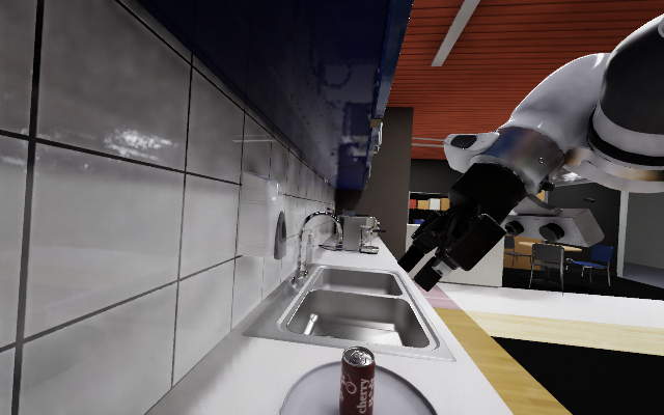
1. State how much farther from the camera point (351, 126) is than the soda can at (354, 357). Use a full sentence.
The range offset of point (351, 126) beyond the soda can at (354, 357) is 14.4 inches.
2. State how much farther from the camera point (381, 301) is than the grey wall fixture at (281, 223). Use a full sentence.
The range offset of point (381, 301) beyond the grey wall fixture at (281, 223) is 11.8 inches.
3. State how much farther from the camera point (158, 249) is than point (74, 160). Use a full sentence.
The range offset of point (158, 249) beyond point (74, 160) is 4.6 inches.
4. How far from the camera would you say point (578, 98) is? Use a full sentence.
Along the camera's viewing axis, point (578, 98) is 10.2 inches out.
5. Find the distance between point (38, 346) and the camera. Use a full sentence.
Point (38, 346) has a depth from the camera of 9.5 inches.
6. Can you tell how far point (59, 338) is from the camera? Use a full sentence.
Point (59, 338) appears at a camera distance of 10.1 inches.
